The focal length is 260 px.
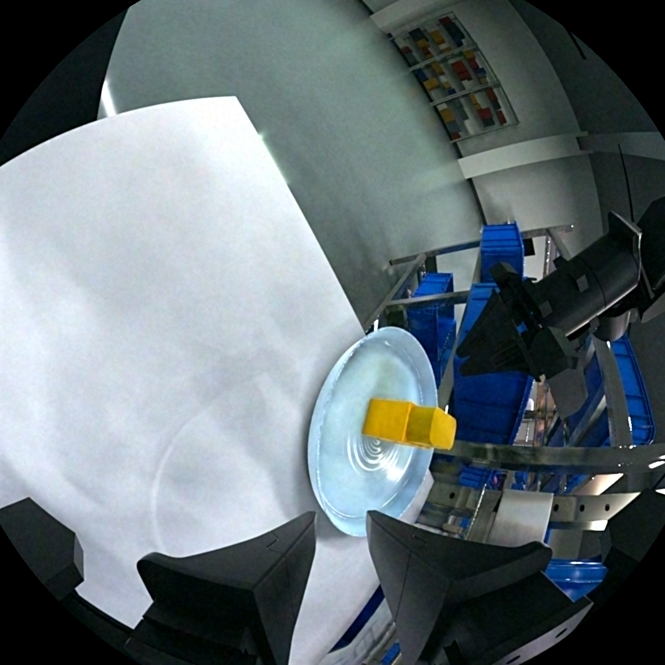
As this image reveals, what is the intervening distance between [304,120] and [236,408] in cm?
172.5

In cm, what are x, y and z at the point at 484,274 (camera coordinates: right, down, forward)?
(62.0, -23.6, 94.0)

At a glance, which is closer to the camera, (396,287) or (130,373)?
(130,373)

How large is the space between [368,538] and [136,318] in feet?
0.466

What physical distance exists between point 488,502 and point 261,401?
43.9cm

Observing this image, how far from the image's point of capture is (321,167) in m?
1.319

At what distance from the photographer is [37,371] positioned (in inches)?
2.42

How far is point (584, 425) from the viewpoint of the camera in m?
0.429

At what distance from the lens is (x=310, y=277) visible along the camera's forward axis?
184 millimetres

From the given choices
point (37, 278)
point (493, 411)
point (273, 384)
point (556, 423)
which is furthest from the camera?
point (556, 423)

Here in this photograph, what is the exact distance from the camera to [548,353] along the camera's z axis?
129 millimetres

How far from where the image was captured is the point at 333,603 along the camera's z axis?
0.166 m

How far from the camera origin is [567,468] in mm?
284

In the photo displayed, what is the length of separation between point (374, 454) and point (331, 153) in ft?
5.588

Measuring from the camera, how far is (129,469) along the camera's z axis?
0.088 metres

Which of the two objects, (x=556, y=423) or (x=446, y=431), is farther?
(x=556, y=423)

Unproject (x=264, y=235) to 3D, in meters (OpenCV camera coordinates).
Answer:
(-0.044, -0.062, 0.158)
